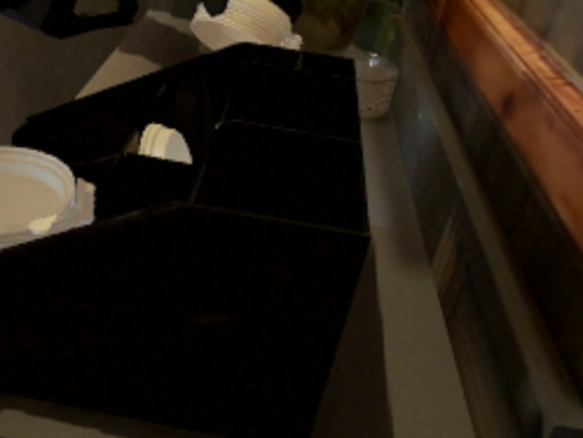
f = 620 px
### Is the point at x=132, y=139 less than 90 cm out from the lens?
Yep

### what depth is the white lid at x=33, y=176 at
Tell me briefly.
41.1 cm.

### I need to know if the black organizer at x=162, y=308 is closer than 60 cm to the camera.
Yep

### In this photo, does the point at x=62, y=305 lie less than 20 cm from the point the shot was taken from?
Nope

### What distance separates the point at x=118, y=387 from the camera? Tell me briefly.
Roughly 35.1 cm from the viewpoint.

